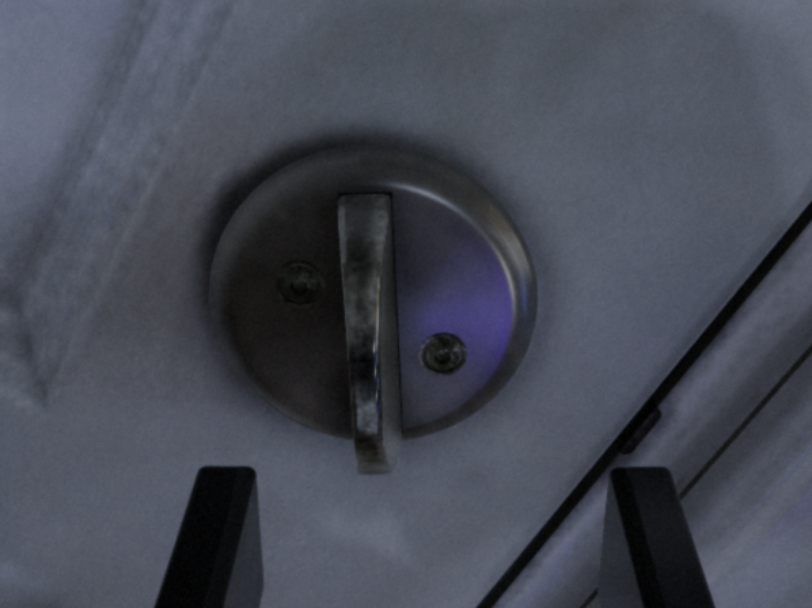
The surface at (6, 453) closer than 1.9 inches to the fingertips?
No
Where do I need to move, side to side and up and down, to be pointing at the surface at (553, 175) in inches?
About 0.9 inches to the right and 1.0 inches up.
After a 5.4 inches push forward along its pointing axis, is the end effector still shy of the surface at (553, 175)?
No
